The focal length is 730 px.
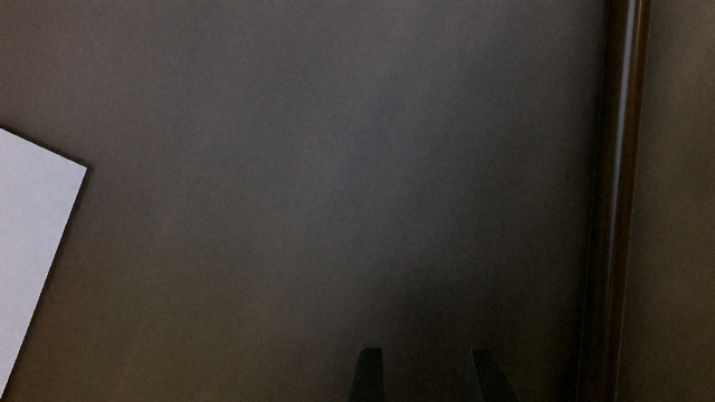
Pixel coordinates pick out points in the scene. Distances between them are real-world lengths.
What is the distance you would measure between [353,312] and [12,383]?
0.261 feet

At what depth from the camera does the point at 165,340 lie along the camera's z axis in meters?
0.164

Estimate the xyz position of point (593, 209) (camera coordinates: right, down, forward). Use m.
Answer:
(0.048, 0.002, 0.148)

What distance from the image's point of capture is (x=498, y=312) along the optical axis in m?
0.160

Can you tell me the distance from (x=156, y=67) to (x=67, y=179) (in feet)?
0.098

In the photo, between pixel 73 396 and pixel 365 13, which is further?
pixel 73 396

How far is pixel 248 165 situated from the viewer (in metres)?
0.155

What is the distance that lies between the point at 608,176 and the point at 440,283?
4.1 cm

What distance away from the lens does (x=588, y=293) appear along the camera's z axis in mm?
152

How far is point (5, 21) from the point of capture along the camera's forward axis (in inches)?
5.88

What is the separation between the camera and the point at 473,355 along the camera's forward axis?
4.51 inches

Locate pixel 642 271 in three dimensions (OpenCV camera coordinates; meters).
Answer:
(0.061, 0.015, 0.158)

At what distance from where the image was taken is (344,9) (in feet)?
0.483

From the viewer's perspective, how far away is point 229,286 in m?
0.161

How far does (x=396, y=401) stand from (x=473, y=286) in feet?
0.105
